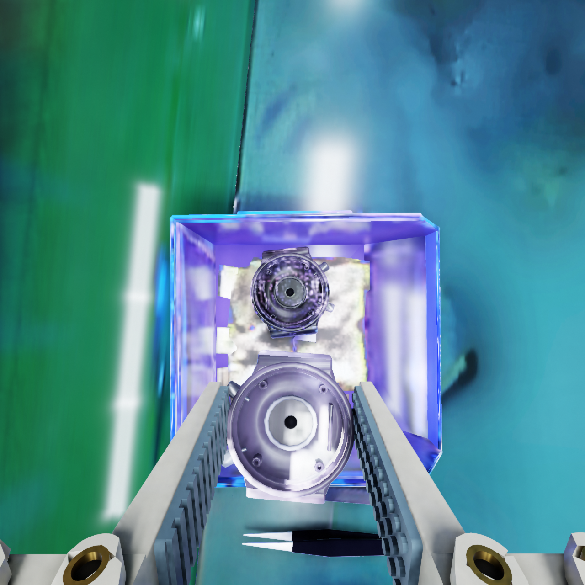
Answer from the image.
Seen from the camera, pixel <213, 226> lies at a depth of 13 centimeters.
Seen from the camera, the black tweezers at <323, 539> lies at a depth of 18 centimeters.
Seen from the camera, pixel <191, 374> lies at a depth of 14 centimeters.
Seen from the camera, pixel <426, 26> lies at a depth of 19 centimeters.
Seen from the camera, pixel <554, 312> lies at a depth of 19 centimeters.
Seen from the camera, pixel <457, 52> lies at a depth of 19 centimeters.
